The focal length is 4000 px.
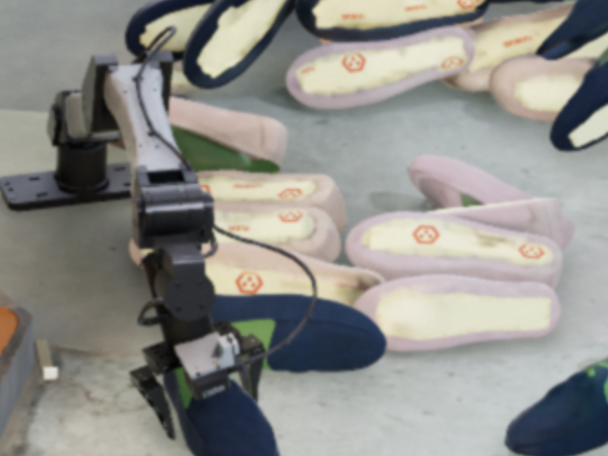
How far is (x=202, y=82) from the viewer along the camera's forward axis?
514.3cm

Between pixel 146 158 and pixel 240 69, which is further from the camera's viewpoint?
pixel 240 69

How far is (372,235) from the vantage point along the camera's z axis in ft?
15.519

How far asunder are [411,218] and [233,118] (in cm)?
35.4

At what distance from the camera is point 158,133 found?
4.459 m

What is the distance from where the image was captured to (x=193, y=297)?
435.0 cm

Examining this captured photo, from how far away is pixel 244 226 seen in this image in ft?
15.602

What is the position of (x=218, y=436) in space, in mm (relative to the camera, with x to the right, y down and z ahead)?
(-94, 230, 4414)

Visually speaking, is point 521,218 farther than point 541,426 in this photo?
Yes

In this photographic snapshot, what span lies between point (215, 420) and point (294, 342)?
19.0cm

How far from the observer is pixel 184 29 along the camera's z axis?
5254mm

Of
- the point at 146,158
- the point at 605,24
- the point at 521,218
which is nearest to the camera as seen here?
the point at 146,158

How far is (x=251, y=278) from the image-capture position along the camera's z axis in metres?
4.683

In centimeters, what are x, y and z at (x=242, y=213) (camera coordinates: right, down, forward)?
(-7.4, -1.7, 476.4)

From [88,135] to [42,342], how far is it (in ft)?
0.965

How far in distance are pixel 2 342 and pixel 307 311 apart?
0.351 m

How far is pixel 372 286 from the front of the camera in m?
4.681

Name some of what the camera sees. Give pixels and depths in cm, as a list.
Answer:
- lilac shoe [516,309]: 467.3 cm
- navy shoe [583,396]: 448.0 cm
